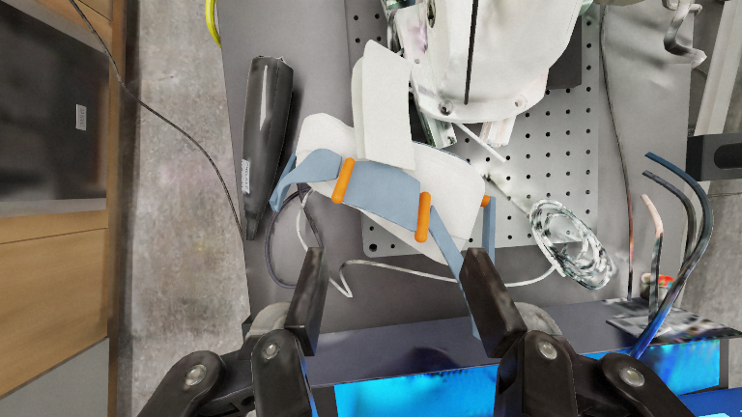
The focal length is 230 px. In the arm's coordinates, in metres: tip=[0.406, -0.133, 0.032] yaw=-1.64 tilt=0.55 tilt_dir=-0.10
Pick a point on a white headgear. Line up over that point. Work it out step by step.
White headgear: pixel (421, 181)
Going straight down, the gripper lands at: (380, 221)
Gap right in the image: about 0.033 m
Gap up in the image: about 0.036 m
Image right, in the arm's axes = (cos(yaw), sin(yaw)) = (cos(-1.64), sin(-1.64)) = (-0.069, -0.998)
Image up, in the arm's axes = (-sin(yaw), cos(yaw)) = (0.998, -0.069)
Move = gap right * image right + gap up * image up = 0.033 * (-0.069, -0.998) + 0.036 * (0.998, -0.069) = (0.034, -0.035) m
New position = tip + move = (0.406, -0.133) + (0.034, -0.035) = (0.440, -0.168) m
Length of the move = sqrt(0.034^2 + (-0.035)^2) = 0.049 m
Lined up to begin with (within 0.02 m)? 0.049 >= 0.02, so no
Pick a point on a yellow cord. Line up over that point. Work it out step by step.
Yellow cord: pixel (214, 34)
Going straight down, the gripper lands at: (380, 221)
Gap right in the image: about -0.235 m
Gap up in the image: about 0.259 m
Image right, in the arm's axes = (cos(yaw), sin(yaw)) = (cos(-1.64), sin(-1.64)) = (-0.069, -0.998)
Image up, in the arm's axes = (-sin(yaw), cos(yaw)) = (0.998, -0.069)
Move = gap right * image right + gap up * image up = -0.235 * (-0.069, -0.998) + 0.259 * (0.998, -0.069) = (0.275, 0.217) m
New position = tip + move = (0.406, -0.133) + (0.275, 0.217) = (0.681, 0.084) m
Length of the move = sqrt(0.275^2 + 0.217^2) = 0.350 m
Lined up to begin with (within 0.02 m)? 0.350 >= 0.02, so no
